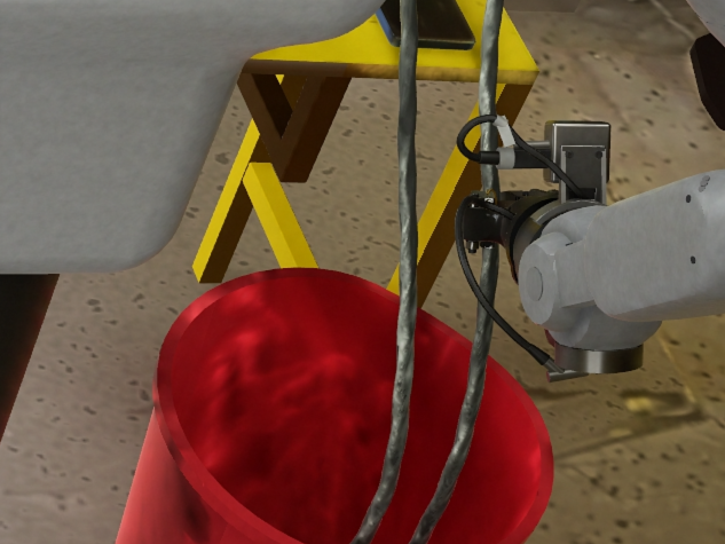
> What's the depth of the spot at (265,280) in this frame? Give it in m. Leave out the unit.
1.91
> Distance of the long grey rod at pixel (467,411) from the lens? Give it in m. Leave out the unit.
1.83
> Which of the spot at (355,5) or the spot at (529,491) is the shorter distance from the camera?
spot at (355,5)
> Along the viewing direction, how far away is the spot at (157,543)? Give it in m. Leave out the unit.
1.82
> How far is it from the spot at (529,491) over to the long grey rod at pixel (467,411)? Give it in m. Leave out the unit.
0.09
